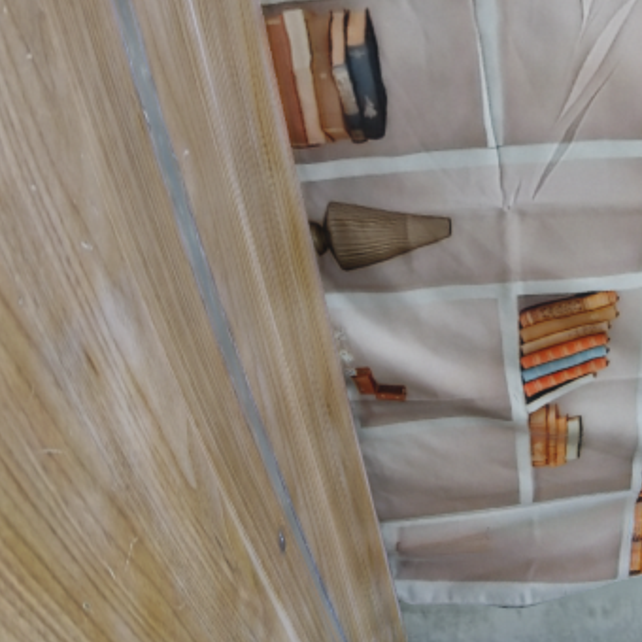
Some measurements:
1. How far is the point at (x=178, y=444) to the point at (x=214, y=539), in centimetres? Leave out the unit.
6.8
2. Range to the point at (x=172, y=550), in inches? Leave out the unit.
13.4
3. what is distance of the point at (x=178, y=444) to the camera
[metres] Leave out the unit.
0.365
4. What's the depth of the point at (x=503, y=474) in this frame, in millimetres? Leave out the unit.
897
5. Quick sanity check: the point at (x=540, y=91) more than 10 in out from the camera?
yes
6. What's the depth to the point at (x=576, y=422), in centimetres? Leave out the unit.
81.5
